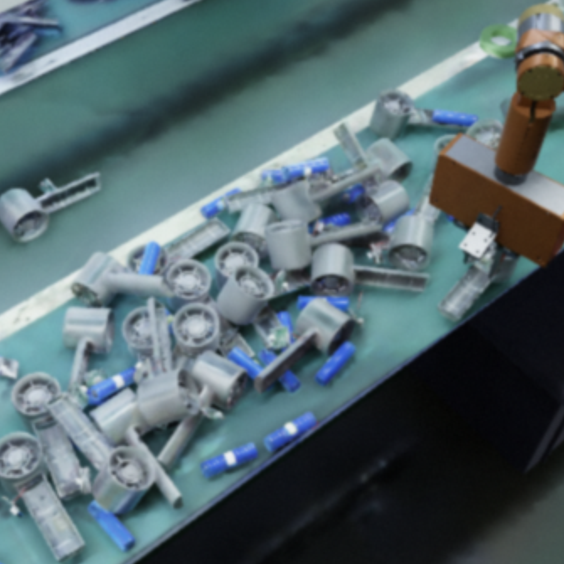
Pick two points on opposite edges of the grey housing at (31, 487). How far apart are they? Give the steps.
Actual size ≈ 15.1 cm
Edges: (5, 434), (67, 558)
Apparent size = √((67 − 5)² + (558 − 434)²) = 139 px
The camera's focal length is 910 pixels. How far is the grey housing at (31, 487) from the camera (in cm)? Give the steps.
Distance = focal length × actual size ÷ apparent size = 910 × 15.1 ÷ 139 = 98.9 cm
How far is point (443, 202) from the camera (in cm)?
105.2
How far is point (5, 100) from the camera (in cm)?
136.9
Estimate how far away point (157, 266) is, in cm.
111.4
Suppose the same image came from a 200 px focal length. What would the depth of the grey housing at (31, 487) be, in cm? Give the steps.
Distance = focal length × actual size ÷ apparent size = 200 × 15.1 ÷ 139 = 21.7 cm
